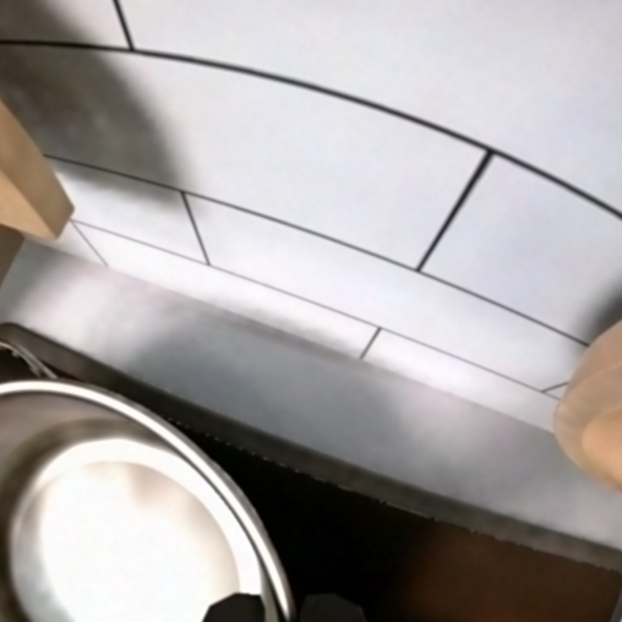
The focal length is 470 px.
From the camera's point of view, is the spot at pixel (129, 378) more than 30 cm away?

Nope.

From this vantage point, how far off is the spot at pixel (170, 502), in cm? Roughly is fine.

13 cm.

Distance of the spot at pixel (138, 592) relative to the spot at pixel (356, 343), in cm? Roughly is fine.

11 cm.

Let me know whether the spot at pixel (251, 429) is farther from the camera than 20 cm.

Nope.

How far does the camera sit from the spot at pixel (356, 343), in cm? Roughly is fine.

14 cm.

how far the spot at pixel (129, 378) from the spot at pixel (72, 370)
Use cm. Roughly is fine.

2 cm.

